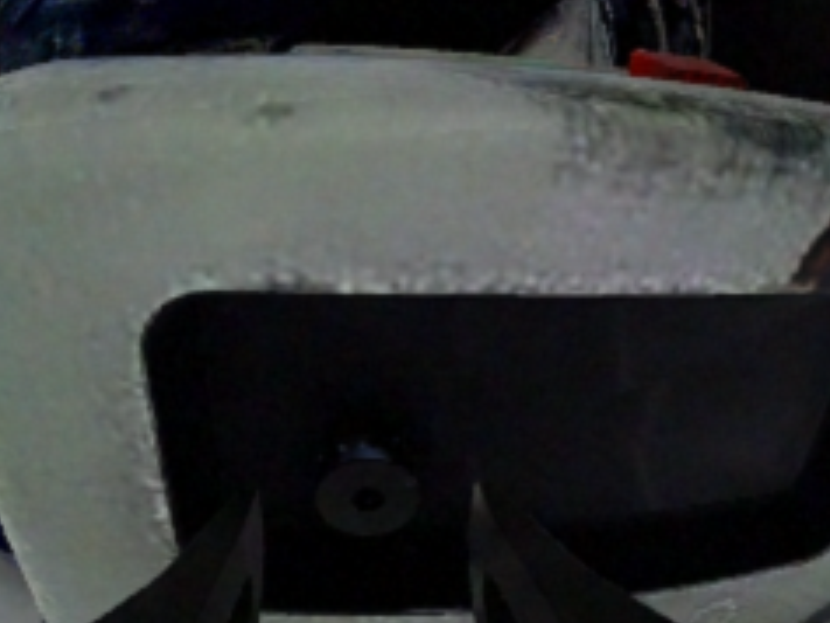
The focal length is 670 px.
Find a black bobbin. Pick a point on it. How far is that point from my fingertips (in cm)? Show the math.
Where the fingertips would meet: pixel (365, 514), depth ≈ 10.8 cm
Black bobbin: pixel (379, 505), depth ≈ 11.0 cm
Ahead = object depth - fingertip depth = 11.0 - 10.8 = 0.2 cm
Right of the fingertips ≈ 0.3 cm
Down from the fingertips ≈ -0.1 cm
Straight-line distance = √(ahead² + right² + down²) = √(0.2² + 0.3² + (-0.1)²) = 0.4 cm
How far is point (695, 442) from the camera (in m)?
0.12
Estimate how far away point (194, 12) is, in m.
0.27
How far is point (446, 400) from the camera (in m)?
0.11
